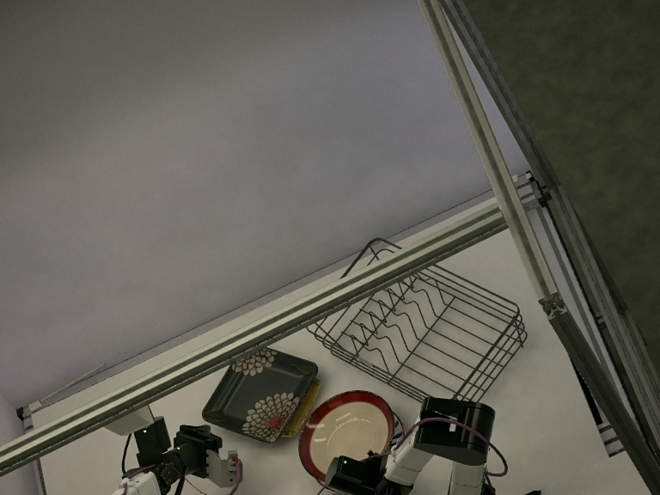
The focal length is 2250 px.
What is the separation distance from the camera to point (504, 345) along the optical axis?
14.090ft

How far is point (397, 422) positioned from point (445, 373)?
13.8 cm

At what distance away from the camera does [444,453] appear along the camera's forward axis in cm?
382.2

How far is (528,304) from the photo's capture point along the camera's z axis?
174.35 inches

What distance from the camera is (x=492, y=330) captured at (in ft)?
14.52

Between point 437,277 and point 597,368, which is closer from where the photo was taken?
point 597,368

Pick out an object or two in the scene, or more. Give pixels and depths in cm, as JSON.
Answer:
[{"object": "black square plate", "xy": [266, 388], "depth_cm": 452.2}, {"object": "black wire dish rack", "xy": [519, 334], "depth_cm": 433.1}]

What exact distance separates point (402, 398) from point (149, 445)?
1.742ft

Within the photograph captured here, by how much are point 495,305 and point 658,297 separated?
91.2 cm

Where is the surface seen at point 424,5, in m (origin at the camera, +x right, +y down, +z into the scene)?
(0.149, -0.379, 3.527)

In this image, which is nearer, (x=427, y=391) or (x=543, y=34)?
(x=427, y=391)

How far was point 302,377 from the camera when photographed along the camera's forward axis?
4506mm

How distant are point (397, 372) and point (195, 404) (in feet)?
1.49

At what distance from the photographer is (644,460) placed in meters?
3.45

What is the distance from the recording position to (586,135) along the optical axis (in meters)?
5.62

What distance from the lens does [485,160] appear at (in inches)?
129.79

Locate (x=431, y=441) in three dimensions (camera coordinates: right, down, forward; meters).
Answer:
(0.172, 0.328, 3.807)

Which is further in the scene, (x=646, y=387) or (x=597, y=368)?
(x=646, y=387)
